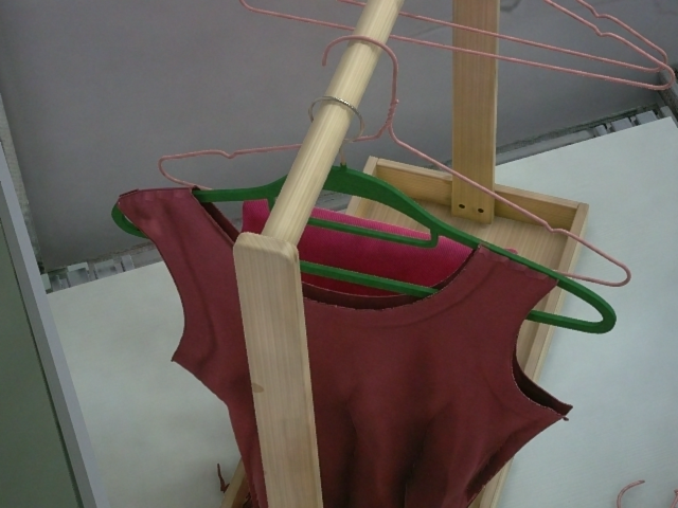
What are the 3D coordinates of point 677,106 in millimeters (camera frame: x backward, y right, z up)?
(-2149, 376, 164)

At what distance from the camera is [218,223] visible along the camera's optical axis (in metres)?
1.557

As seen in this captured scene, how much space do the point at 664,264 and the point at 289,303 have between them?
2.542ft

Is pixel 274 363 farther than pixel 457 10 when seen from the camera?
No

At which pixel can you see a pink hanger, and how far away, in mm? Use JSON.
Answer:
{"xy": [545, 223], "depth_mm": 1515}

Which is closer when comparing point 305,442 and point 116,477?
point 305,442

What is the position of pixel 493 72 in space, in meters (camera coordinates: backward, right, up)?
(-1.854, 0.148, 0.174)

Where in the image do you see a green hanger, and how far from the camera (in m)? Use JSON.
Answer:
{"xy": [361, 183], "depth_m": 1.443}

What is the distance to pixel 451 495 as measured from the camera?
5.509 feet

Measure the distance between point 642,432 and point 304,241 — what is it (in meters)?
0.450

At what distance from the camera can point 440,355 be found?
157.6 cm

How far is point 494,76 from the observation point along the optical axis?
73.18 inches

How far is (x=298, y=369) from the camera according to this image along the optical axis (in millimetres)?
1381

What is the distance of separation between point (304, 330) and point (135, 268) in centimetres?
75.3

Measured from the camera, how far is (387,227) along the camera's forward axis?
5.206 ft

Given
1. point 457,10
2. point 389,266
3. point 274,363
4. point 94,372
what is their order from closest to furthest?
point 274,363 → point 389,266 → point 457,10 → point 94,372

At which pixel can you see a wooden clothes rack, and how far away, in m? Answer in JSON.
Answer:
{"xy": [263, 262], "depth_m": 1.294}

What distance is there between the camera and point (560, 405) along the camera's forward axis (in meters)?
1.607

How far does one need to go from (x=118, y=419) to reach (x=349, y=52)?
0.625 m

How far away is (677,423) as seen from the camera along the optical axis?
73.94 inches
